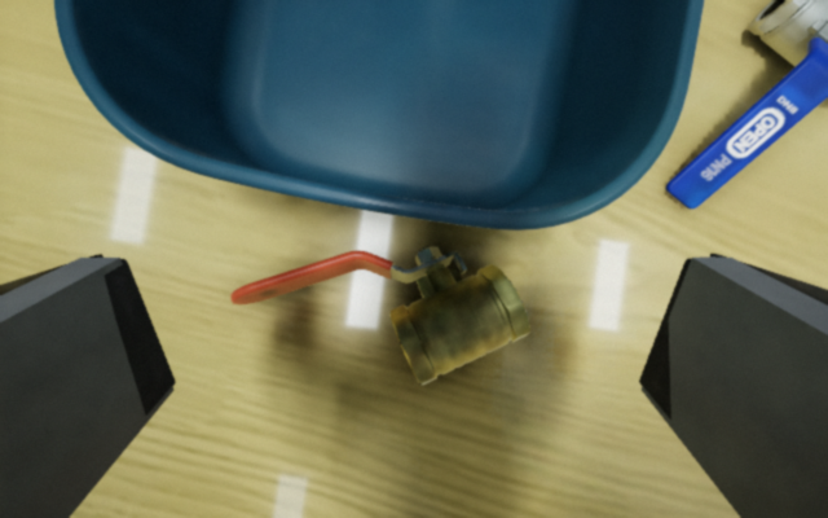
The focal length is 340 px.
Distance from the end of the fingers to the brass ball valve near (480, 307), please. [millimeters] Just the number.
60
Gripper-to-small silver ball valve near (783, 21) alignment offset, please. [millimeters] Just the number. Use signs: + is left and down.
[-160, -65]
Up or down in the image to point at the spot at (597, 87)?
up
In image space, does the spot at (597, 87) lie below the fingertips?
No
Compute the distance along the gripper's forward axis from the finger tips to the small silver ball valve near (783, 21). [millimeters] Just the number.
115
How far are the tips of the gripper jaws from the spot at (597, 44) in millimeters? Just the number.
127
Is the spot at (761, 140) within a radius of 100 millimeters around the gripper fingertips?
No
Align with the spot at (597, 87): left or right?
right
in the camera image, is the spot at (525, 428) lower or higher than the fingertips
Lower
